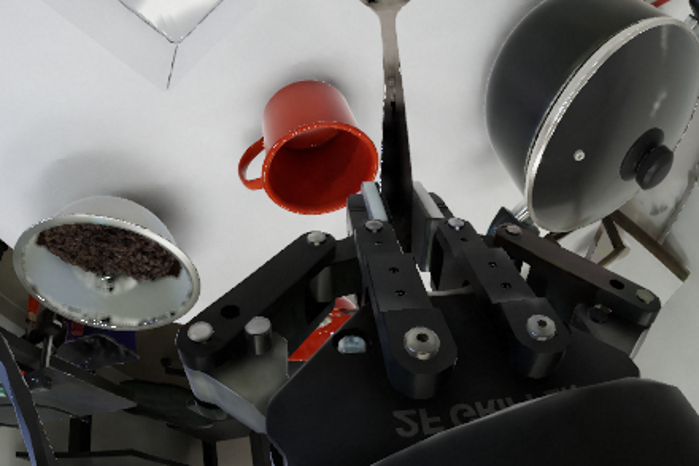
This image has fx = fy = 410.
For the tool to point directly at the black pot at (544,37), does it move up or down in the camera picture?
up
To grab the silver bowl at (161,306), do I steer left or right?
left
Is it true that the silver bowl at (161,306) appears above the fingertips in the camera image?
no
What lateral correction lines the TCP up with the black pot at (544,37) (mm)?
right 157 mm
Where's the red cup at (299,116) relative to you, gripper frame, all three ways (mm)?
left 39 mm, up 2 mm, forward 141 mm
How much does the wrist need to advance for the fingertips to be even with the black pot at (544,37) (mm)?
roughly 150 mm
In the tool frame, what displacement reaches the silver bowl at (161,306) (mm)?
left 203 mm, down 224 mm, forward 193 mm
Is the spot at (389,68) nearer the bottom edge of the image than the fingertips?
no
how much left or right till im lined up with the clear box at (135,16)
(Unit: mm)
left 164 mm
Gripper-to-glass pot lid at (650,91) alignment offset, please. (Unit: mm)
right 235 mm, up 52 mm
